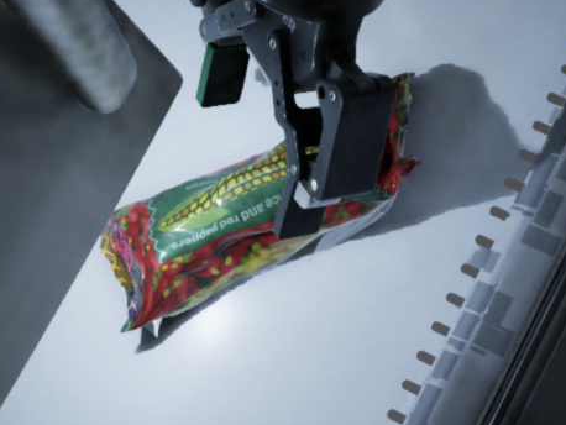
Depth-wise, the spot at pixel (137, 3) or the spot at pixel (482, 407): which comes first? Answer in a sentence. -> The spot at pixel (482, 407) is nearer.
Estimate the distance from the camera to the spot at pixel (231, 52). Answer in a sentence. -> I'd say 39.1 in.
What distance separates the spot at pixel (26, 294) from the camera? Tell me briefly. -> Depth: 32.9 in.
Give an estimate of the distance between the spot at pixel (482, 407) and the spot at pixel (231, 52). Answer in a sentence. -> They're about 8.9 in apart.
